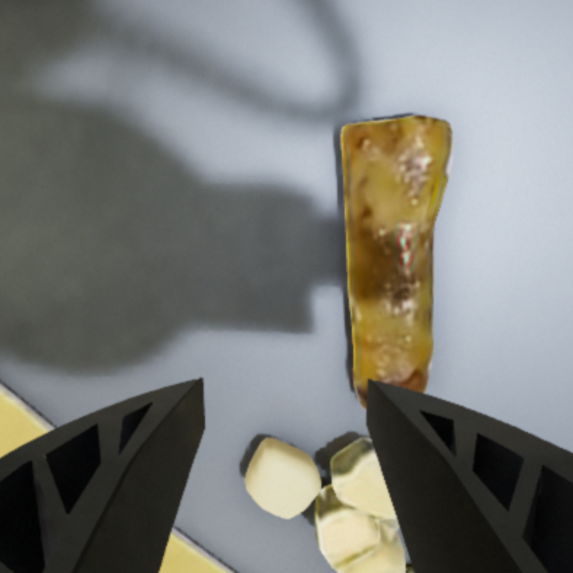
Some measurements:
sensor-to-point (146, 271) distance - 6.5 inches.
estimated depth of the glossy brown slab at pixel (378, 239) - 5.9 inches.
range the glossy brown slab at pixel (378, 239) to point (434, 512) - 3.2 inches.
sensor-to-point (320, 61) distance - 5.8 inches.
point (179, 441) depth (from camera) - 3.9 inches.
range to point (547, 538) - 3.1 inches.
